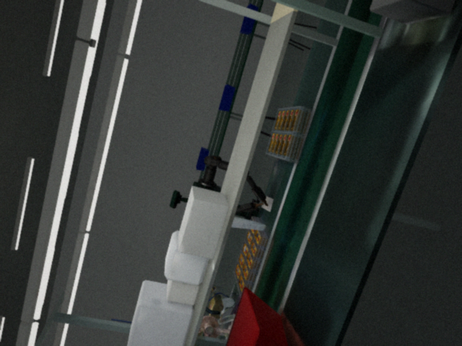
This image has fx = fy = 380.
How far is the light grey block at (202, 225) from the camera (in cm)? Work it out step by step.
Real span ≈ 38.5 cm
Opposite edges: (194, 255), (212, 190)
Apparent span = √((212 - 194)² + (255 - 190)²) = 67 px
Distance = focal length × real span / apparent span = 380 × 38.5 / 67 = 218.4 cm
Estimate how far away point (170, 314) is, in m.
2.24
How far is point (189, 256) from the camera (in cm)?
218.2
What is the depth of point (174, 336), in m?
2.28
